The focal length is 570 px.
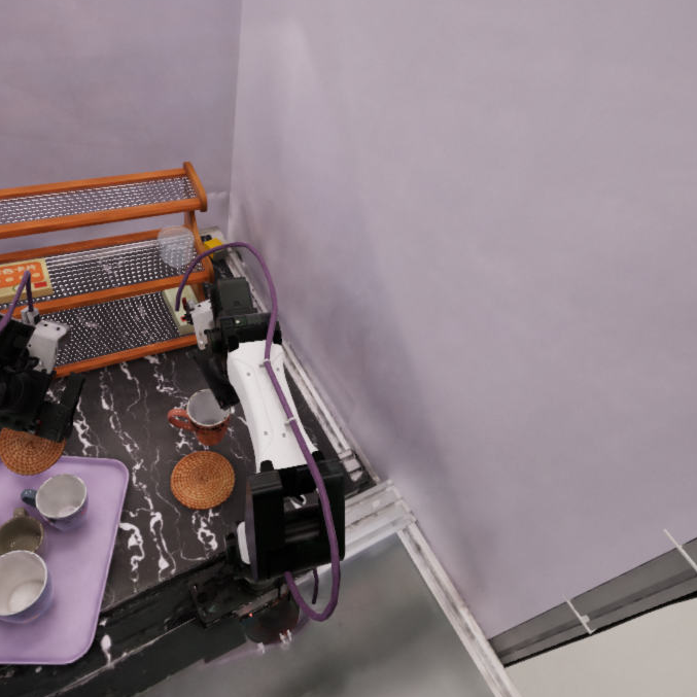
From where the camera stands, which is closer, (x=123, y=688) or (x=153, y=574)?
(x=123, y=688)

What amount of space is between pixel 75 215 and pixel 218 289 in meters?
0.315

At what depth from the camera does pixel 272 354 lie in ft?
2.162

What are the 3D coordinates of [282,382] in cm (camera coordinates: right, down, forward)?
(-7.3, 3.8, 63.4)

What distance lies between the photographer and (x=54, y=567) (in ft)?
2.840

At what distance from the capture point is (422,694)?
87.1cm

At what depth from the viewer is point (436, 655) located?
90.8 cm

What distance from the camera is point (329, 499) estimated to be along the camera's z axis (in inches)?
21.88

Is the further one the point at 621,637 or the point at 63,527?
the point at 621,637

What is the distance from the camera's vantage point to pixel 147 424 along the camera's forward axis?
3.404 feet

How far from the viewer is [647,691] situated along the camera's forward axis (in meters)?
1.682

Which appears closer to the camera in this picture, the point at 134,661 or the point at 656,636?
the point at 134,661

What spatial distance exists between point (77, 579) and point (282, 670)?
1.105 ft

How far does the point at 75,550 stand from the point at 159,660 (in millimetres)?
212

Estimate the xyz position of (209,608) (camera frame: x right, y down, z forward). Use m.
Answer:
(-0.209, 0.391, 0.861)

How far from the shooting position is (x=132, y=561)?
896 mm

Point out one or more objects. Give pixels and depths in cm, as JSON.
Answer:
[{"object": "translucent jar", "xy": [180, 248], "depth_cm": 102.7}, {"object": "woven brown coaster", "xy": [193, 478], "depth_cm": 98.9}, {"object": "grey blue cup", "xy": [62, 499], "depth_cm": 90.6}]

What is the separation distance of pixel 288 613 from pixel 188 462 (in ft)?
0.991
